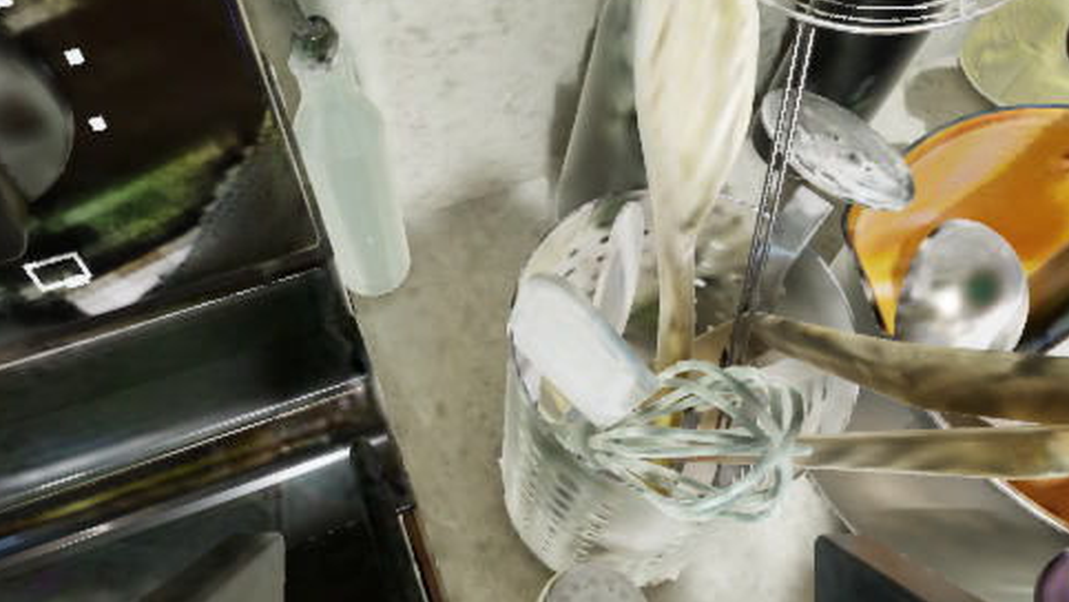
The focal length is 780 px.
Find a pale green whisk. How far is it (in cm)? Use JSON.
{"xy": [585, 439], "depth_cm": 29.8}
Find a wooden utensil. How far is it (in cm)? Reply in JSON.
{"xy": [1052, 388], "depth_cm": 15.6}
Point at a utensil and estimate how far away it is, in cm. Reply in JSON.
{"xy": [623, 237], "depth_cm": 28.3}
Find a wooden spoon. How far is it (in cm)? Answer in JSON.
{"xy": [704, 87], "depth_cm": 21.9}
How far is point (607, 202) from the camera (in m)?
0.29
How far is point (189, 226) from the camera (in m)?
0.23
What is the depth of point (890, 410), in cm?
33.7
